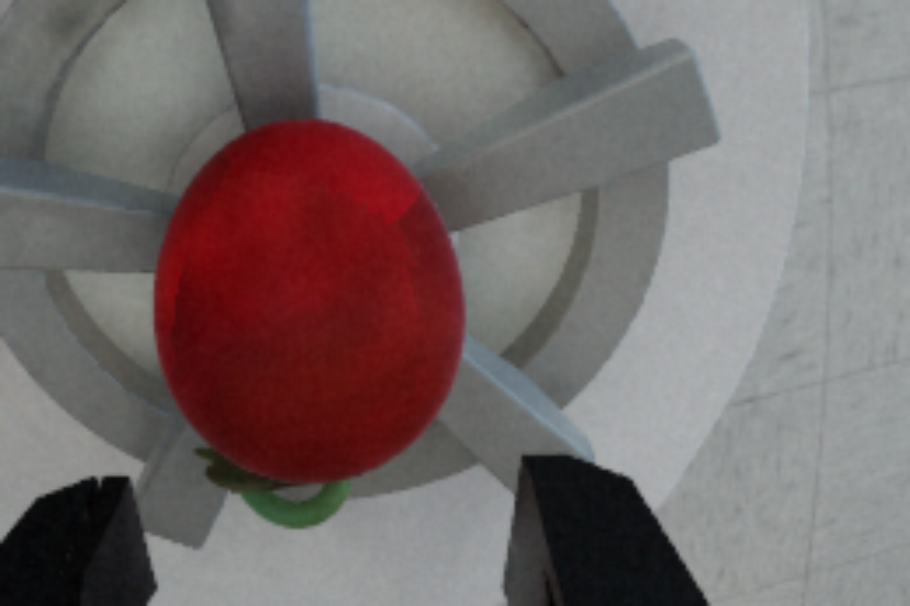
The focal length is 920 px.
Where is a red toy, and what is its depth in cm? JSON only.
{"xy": [313, 320], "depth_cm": 11.6}
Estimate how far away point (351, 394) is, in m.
0.121
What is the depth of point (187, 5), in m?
0.144
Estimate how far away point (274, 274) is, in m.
0.115
